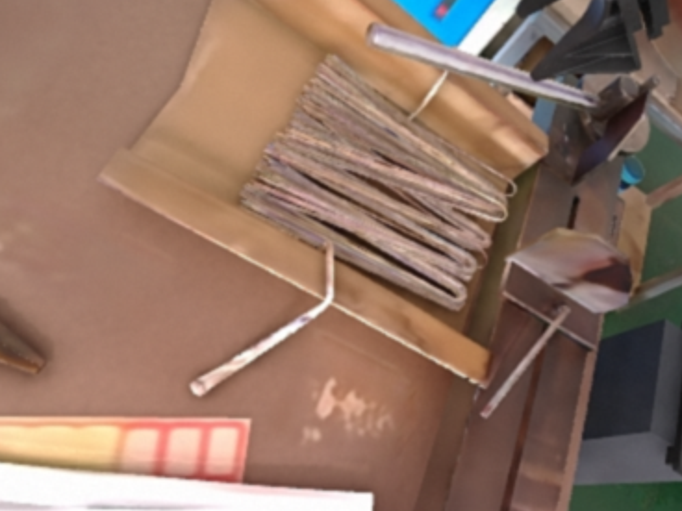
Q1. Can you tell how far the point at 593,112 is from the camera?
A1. 0.533 meters.

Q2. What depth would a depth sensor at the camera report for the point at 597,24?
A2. 0.357 meters.

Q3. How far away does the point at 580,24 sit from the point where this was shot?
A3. 0.378 meters.

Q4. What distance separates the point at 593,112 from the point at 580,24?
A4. 0.176 meters.

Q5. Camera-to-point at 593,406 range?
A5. 0.633 meters.

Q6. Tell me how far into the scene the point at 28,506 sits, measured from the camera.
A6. 0.339 meters.

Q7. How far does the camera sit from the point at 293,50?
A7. 0.533 meters.

